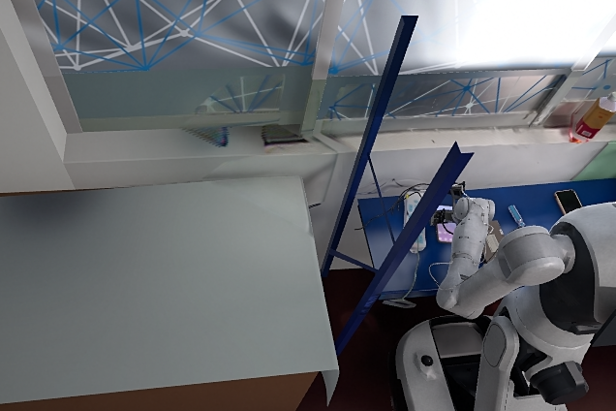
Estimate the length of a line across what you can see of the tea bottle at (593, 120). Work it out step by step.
Physical span ≈ 14.9 cm
Edge pixels: (581, 135), (610, 101)
Span in pixels = √((610 - 581)² + (135 - 101)²) = 45 px
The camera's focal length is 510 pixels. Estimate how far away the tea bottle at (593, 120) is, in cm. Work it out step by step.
Distance = focal length · physical span / span in pixels = 510 · 14.9 / 45 = 168.9 cm
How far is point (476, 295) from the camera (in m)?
1.39
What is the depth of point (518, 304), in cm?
153.9
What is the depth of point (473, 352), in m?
2.19
